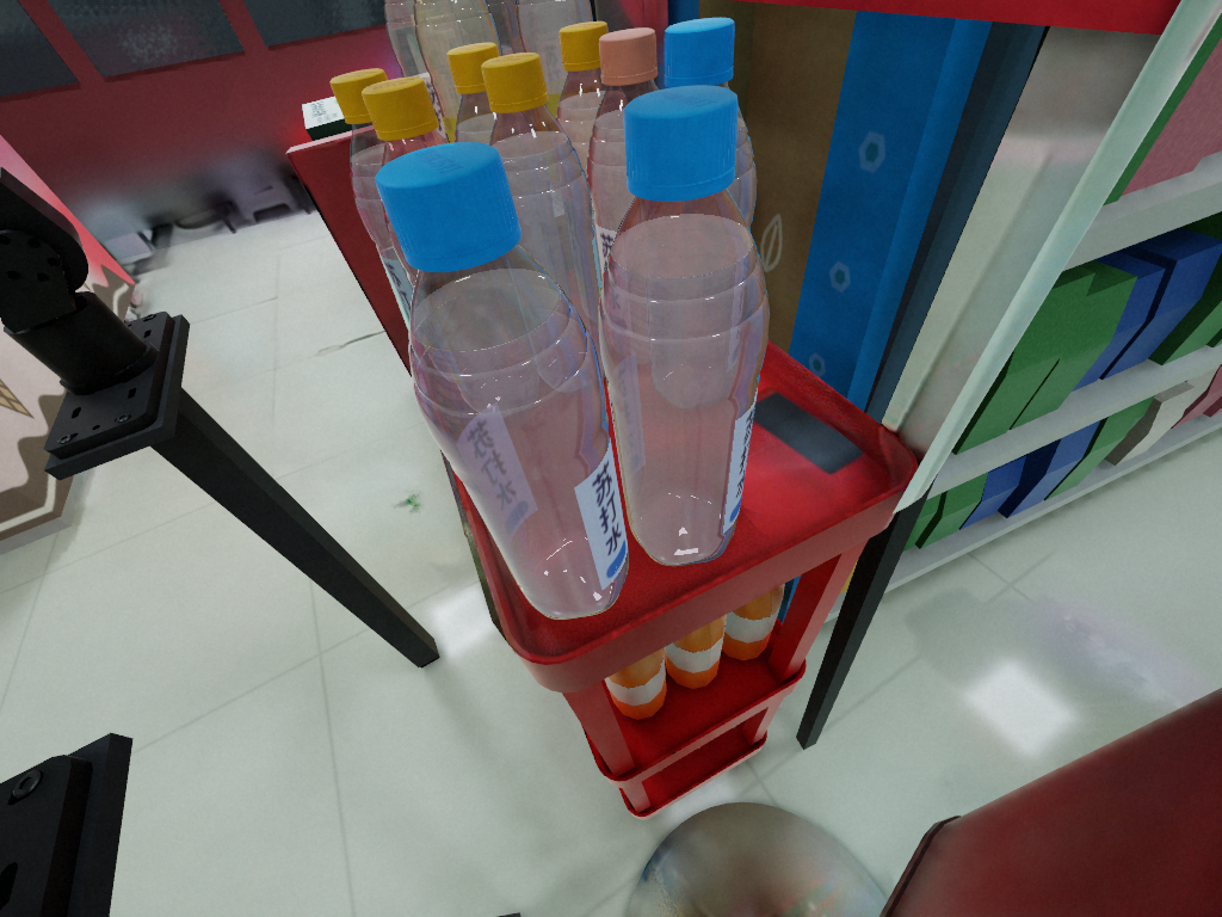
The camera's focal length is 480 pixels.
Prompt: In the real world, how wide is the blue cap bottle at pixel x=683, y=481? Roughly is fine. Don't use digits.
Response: Six centimetres

